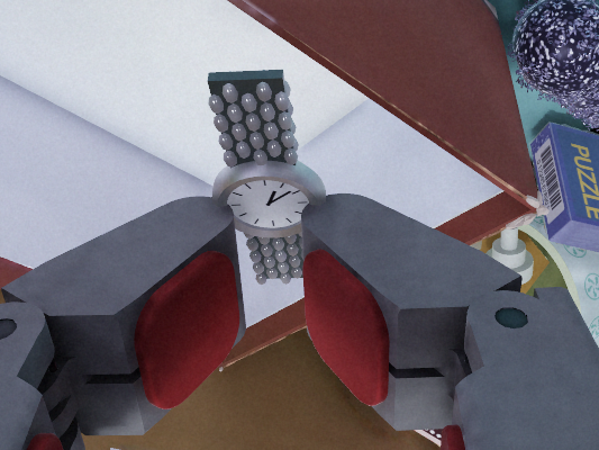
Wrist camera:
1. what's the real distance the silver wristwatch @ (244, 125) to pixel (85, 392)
65 mm.
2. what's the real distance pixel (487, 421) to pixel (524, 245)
255 mm.
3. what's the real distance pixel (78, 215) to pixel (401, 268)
222 mm.
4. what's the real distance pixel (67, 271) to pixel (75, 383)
23 mm.
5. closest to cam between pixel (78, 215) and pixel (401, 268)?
Pixel (401, 268).
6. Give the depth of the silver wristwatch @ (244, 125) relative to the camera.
154 mm.
